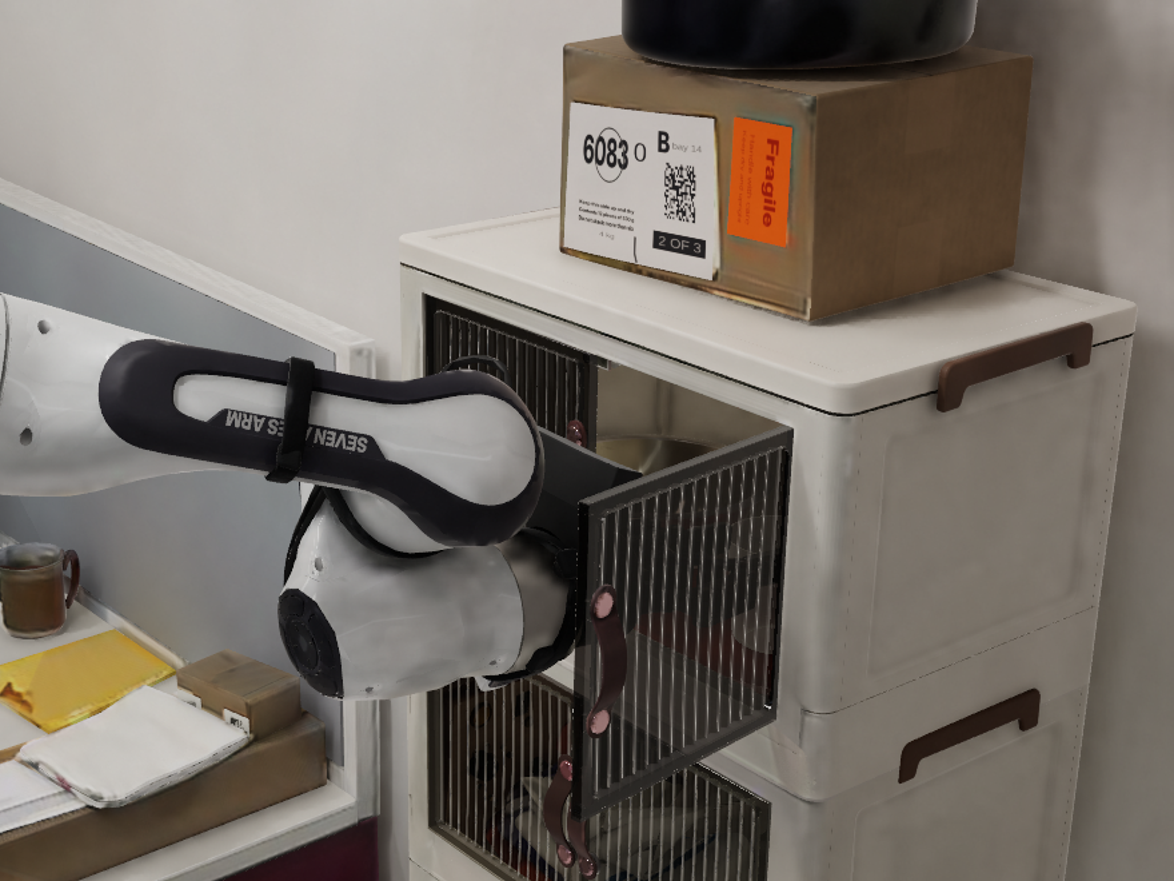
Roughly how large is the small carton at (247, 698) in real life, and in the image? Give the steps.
Actual size ≈ 15.7 cm
Endpoints: (176, 670), (299, 720)
Size in pixels = √((299 − 176)² + (720 − 670)²) = 133 px
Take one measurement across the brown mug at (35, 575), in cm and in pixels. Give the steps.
Actual size ≈ 13.9 cm
Endpoints: (31, 542), (45, 636)
Size in pixels = √((45 − 31)² + (636 − 542)²) = 95 px
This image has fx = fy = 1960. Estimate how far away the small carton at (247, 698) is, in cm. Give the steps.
Distance = focal length × actual size / size in pixels = 1960 × 15.7 / 133 = 231.4 cm
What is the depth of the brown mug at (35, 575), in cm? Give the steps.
Distance = focal length × actual size / size in pixels = 1960 × 13.9 / 95 = 286.8 cm
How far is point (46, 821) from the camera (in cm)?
210.0
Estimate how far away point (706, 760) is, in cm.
135.0
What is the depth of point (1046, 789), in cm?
144.8
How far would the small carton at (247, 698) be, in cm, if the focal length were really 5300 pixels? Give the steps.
Distance = focal length × actual size / size in pixels = 5300 × 15.7 / 133 = 625.6 cm
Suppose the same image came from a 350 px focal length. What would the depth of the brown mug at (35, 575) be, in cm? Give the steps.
Distance = focal length × actual size / size in pixels = 350 × 13.9 / 95 = 51.2 cm
